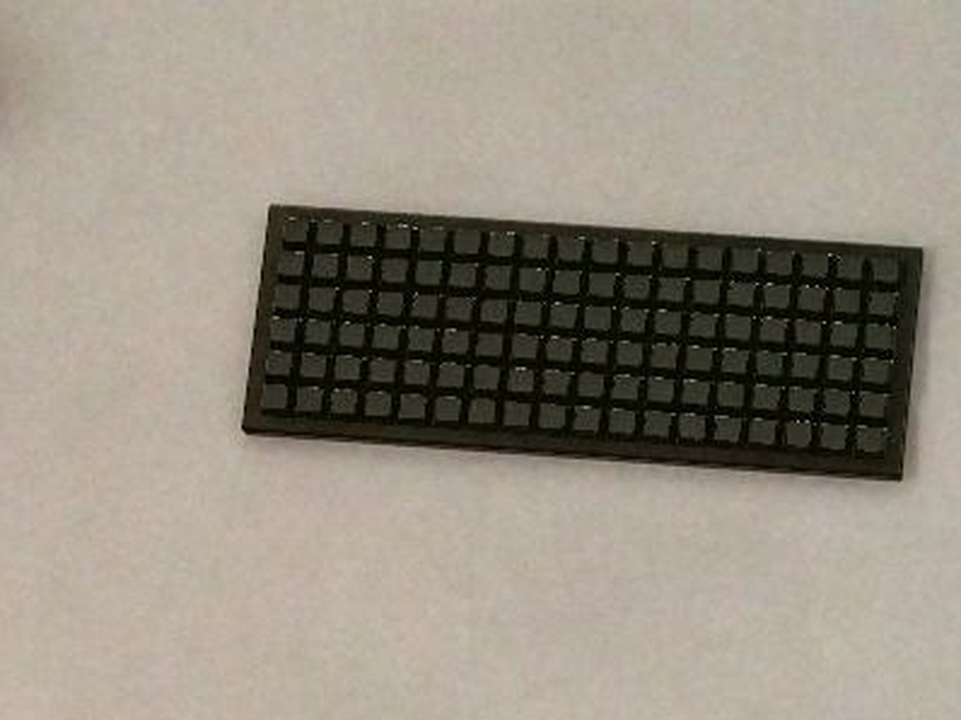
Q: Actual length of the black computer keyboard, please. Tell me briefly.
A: Lengthwise, the black computer keyboard comes in at around 0.36 meters.
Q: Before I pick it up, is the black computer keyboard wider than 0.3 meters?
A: nope
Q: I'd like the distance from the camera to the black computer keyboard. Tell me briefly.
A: Seen from the camera, the black computer keyboard lies at a depth of 2.85 meters.
